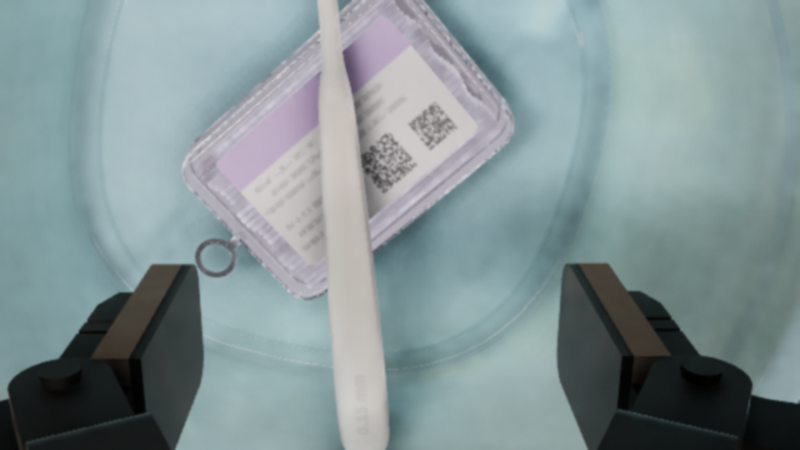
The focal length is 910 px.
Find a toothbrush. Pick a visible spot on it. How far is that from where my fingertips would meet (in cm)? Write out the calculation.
Where the fingertips would meet: at (381, 318), depth ≈ 15.6 cm
Toothbrush: at (366, 421), depth ≈ 27.2 cm
Forward = object depth − fingertip depth = 27.2 − 15.6 = 11.6 cm
Right of the fingertips ≈ -0.7 cm
Down from the fingertips ≈ 4.3 cm
Distance = √(forward² + right² + down²) = √(11.6² + (-0.7)² + 4.3²) = 12.4 cm
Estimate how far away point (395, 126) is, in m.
0.260
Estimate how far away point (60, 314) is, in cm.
27.5
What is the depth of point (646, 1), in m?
0.257
